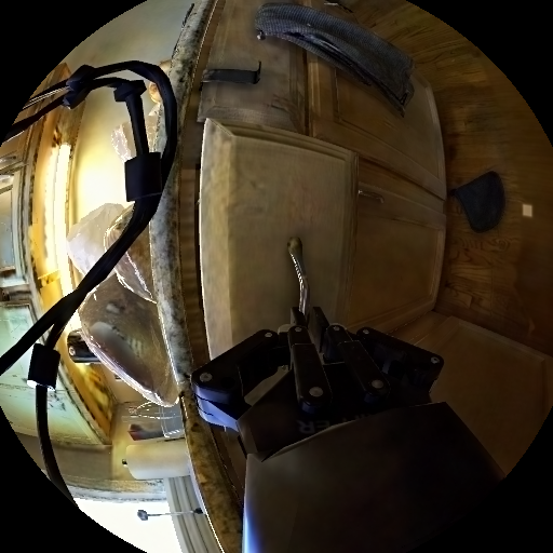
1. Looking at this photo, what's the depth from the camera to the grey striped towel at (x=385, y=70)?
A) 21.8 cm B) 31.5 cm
A
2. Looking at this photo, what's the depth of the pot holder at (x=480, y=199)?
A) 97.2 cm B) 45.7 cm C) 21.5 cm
B
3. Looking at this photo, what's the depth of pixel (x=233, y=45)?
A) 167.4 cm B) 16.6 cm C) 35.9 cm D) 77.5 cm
B
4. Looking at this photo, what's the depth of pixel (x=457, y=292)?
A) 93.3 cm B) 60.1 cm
B
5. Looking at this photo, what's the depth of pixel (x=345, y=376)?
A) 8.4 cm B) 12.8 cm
A
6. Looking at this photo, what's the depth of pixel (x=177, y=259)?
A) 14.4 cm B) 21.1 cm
B
